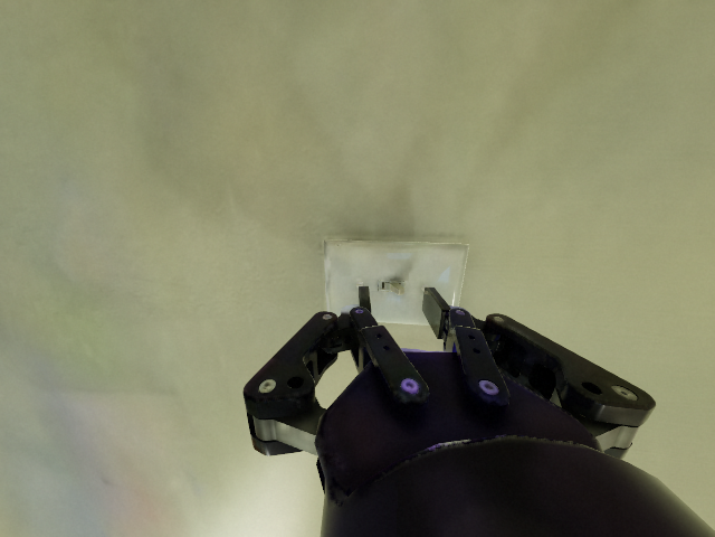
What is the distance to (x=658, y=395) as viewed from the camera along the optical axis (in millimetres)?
202

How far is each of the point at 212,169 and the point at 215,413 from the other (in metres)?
0.307

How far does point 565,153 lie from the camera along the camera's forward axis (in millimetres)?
154

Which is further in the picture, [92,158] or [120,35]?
[92,158]

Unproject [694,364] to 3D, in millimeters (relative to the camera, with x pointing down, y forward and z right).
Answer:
(86, 189, 303)

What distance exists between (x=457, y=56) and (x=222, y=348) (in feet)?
1.139

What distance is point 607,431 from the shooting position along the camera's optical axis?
0.068 meters

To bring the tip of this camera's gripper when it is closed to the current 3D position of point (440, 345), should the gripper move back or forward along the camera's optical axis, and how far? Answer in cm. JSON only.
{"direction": "forward", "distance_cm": 4.4}

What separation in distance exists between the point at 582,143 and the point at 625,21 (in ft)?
0.219

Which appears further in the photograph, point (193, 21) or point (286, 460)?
point (286, 460)

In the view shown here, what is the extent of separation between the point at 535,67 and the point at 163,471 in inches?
26.34

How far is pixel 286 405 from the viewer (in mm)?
69

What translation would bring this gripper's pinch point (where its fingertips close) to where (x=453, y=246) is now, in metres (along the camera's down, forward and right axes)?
(-0.042, 0.009, 0.051)

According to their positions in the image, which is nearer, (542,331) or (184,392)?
(542,331)

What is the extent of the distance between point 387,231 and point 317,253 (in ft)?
0.223

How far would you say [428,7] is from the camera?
13.9 centimetres

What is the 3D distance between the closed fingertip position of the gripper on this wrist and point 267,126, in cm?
17.4

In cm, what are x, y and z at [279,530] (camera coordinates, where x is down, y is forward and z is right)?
(44.3, 35.6, -13.1)

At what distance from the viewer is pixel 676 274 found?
16.9 centimetres

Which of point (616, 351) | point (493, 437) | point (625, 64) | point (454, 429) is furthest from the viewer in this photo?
point (616, 351)

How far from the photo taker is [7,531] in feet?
1.638

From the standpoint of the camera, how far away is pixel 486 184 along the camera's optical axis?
0.166 m

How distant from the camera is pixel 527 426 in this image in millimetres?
62

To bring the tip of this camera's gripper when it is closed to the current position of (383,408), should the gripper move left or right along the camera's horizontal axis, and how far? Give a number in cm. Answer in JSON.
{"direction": "left", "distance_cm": 2.2}

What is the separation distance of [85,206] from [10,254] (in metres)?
0.138

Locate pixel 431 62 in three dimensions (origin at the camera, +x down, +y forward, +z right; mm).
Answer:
(-144, 147, 52)

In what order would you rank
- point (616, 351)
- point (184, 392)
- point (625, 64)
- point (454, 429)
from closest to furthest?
1. point (454, 429)
2. point (625, 64)
3. point (616, 351)
4. point (184, 392)
